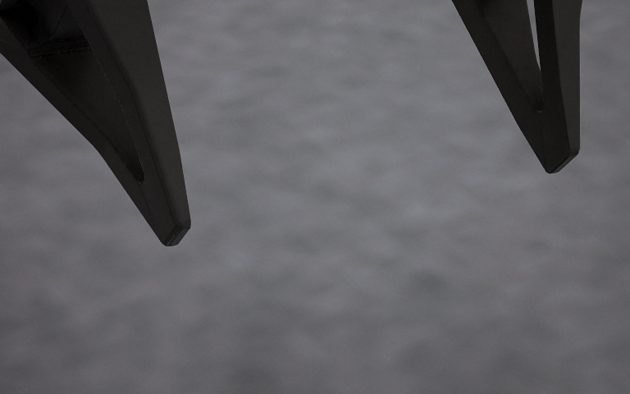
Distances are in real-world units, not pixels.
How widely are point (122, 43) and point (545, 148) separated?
0.117 metres

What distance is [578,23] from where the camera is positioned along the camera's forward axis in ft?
1.758

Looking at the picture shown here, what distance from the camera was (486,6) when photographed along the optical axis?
0.571m

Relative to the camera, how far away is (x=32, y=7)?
527mm

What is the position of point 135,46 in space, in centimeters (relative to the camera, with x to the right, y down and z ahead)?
(-4.0, -3.4, 49.2)

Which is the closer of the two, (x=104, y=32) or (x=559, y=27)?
(x=104, y=32)

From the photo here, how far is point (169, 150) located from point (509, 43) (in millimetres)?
111

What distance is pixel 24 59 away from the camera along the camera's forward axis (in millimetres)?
530

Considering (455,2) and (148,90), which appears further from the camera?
(455,2)

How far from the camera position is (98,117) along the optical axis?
51.9 centimetres

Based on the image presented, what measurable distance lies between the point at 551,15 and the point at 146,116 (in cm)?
10.7

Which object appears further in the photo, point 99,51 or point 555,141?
point 555,141

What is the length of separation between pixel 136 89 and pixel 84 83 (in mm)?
37

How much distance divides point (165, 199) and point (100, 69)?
1.93 inches

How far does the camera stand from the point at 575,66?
53.5cm

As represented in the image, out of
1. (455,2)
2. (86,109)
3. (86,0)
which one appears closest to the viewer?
(86,0)

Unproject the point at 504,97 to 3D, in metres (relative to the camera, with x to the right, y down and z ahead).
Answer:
(0.049, -0.026, 0.562)

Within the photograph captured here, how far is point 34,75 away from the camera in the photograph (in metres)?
0.530

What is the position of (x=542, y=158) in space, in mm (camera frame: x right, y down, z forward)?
(57, -10, 548)

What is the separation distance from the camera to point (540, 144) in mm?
548

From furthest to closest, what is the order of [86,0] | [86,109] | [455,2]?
1. [455,2]
2. [86,109]
3. [86,0]

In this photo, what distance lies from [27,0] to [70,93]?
0.081ft

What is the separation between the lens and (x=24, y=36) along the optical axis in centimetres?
52.7
